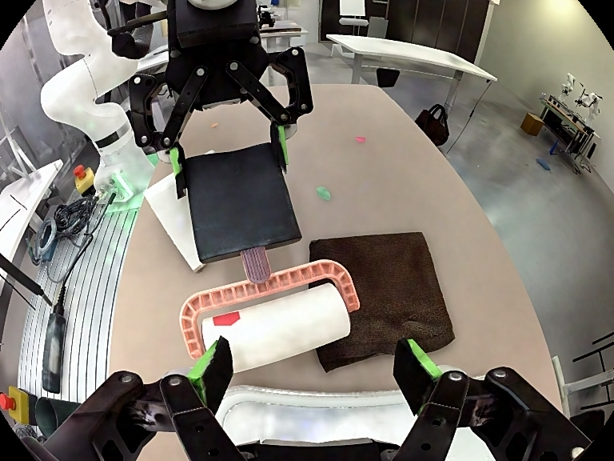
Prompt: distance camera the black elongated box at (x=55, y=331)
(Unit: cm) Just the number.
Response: 29.4

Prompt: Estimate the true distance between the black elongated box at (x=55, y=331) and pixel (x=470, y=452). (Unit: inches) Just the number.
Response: 29.2

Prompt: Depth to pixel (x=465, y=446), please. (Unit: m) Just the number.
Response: 0.154

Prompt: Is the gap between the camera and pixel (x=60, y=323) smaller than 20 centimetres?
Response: No

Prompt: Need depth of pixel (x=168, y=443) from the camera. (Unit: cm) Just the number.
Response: 15.9

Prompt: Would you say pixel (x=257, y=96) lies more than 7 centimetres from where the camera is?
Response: Yes

